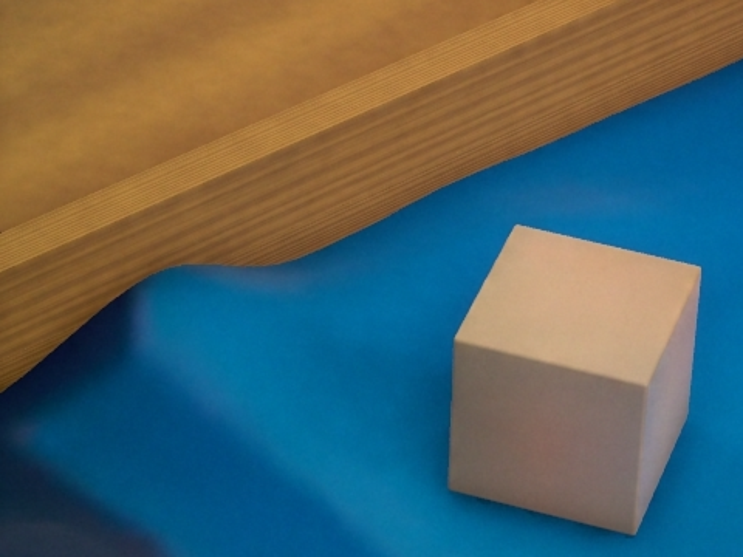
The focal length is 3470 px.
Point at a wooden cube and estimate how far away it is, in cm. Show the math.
Location: (604, 342)
Endpoints: (539, 511), (601, 244)
Size in pixels = √((601 - 539)² + (511 - 244)²) = 274 px
True size ≈ 4.2 cm
Depth = focal length · true size / size in pixels = 3470 · 4.2 / 274 = 53.2 cm
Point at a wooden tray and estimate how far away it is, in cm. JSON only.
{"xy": [420, 121], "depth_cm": 57.3}
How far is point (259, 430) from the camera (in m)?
0.529
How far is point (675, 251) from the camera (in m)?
0.575
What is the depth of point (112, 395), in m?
0.537
